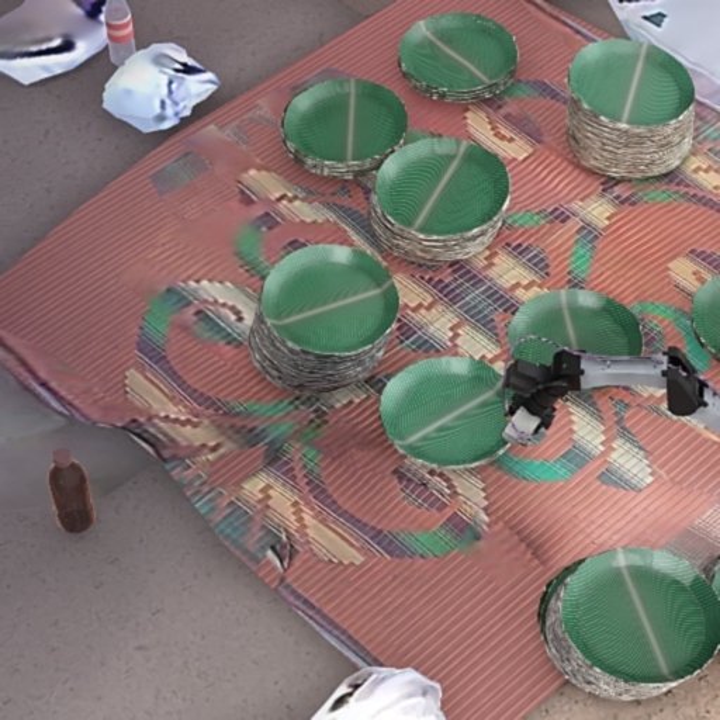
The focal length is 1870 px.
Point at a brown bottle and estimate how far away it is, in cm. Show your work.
Pixel: (75, 515)
Endpoints: (50, 494), (88, 486)
Size in the image = √((88 − 50)² + (494 − 486)²) = 39 px
True size ≈ 8.1 cm
Distance from the camera = focal length × true size / size in the image = 1870 × 8.1 / 39 = 388.4 cm
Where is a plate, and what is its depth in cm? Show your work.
Pixel: (362, 123)
Endpoints: (284, 121), (407, 121)
Size in the image = 407 − 284 = 123 px
True size ≈ 31.8 cm
Distance from the camera = focal length × true size / size in the image = 1870 × 31.8 / 123 = 483.5 cm
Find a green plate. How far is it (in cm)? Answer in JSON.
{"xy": [460, 412], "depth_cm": 426.4}
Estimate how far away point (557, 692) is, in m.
3.813
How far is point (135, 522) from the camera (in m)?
4.102
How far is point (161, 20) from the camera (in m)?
5.198
